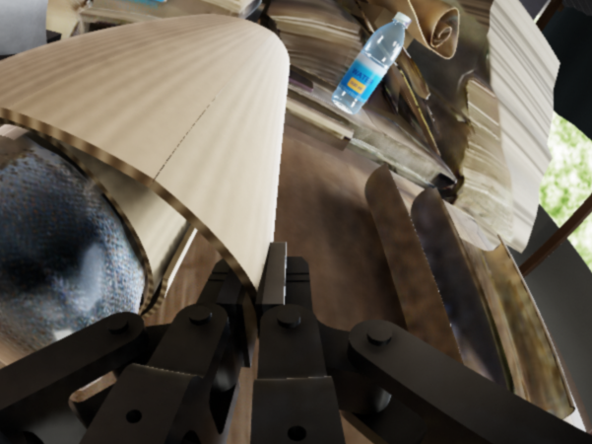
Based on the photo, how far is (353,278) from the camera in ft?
1.089

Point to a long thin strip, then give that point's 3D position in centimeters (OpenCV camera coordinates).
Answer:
[342,138], at (8.6, -15.5, 57.3)

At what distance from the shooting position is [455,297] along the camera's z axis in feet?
0.924

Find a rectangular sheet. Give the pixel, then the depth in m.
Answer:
(171, 134), 0.070 m

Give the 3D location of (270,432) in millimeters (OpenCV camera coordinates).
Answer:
(-3, 27, 35)

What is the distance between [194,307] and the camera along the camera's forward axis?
0.223 ft

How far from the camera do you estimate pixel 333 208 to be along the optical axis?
41.8 centimetres

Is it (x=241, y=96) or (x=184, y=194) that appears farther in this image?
(x=241, y=96)

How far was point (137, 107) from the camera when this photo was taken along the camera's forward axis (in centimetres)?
6.9

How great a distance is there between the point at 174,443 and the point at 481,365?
254mm

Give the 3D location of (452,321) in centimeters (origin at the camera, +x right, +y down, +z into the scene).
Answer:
(14.9, 9.4, 26.6)

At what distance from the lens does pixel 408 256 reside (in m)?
0.315

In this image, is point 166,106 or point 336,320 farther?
point 336,320

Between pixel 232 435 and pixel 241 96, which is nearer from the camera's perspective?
pixel 241 96

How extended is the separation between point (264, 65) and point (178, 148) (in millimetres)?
154

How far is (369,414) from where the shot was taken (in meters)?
0.061

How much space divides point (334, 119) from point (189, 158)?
0.529 meters

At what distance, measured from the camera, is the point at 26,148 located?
80 mm

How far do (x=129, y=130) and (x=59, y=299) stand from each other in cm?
5.6

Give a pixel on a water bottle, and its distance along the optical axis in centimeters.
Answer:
(374, 48), 51.4 centimeters
